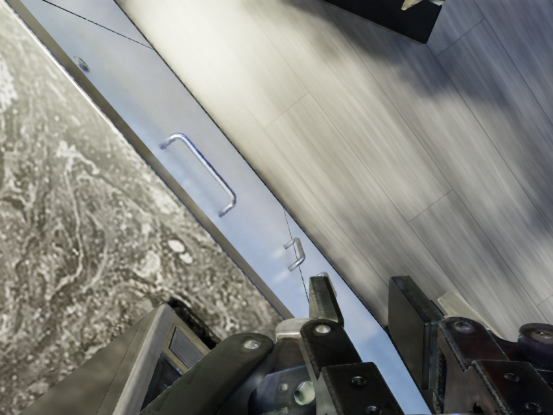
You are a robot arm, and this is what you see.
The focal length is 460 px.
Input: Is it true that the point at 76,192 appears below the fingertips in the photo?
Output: No.
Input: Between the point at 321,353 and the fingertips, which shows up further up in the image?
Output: The fingertips are further up in the image.
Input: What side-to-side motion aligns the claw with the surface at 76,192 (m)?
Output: About 0.194 meters to the left, I think.
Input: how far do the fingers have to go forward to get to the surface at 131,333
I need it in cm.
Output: Something like 20.0 centimeters.
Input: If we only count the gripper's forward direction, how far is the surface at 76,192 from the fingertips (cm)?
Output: Approx. 24.0 centimeters.
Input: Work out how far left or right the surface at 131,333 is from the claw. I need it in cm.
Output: 14.3 centimeters to the left, approximately.
